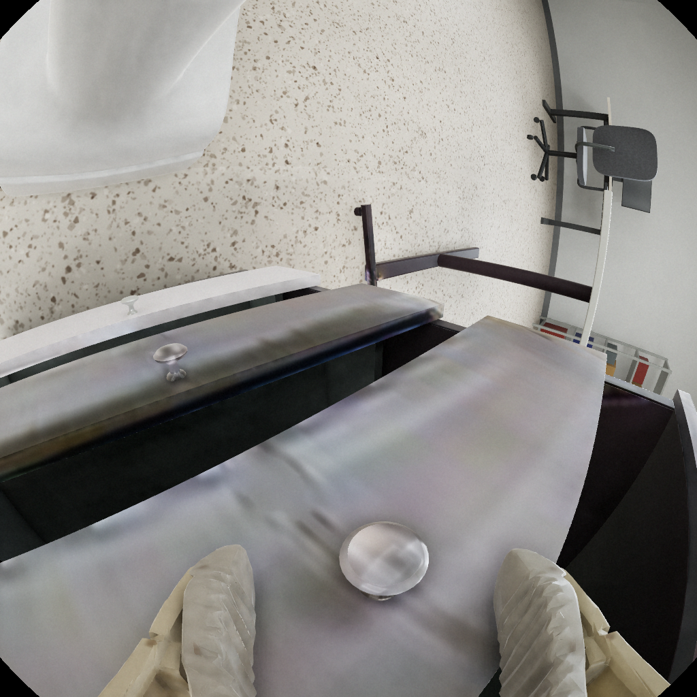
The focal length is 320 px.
Which is closer to the gripper's jaws: point (10, 417), or point (659, 519)? Reply in plain English. Answer: Nearer: point (659, 519)
How far is point (333, 431) laterally from where the fingertips are? Reply in plain English. Answer: Roughly 0.7in left for point (333, 431).
find the forward offset of point (333, 431) from the fingertips along the gripper's pointing direction
Reply in plain English. Answer: Around 3.4in forward.
Point (333, 431): how far above or below the gripper axis, as the wrist camera sees it? Reply in plain English. Answer: Around 0.6in up, I think.
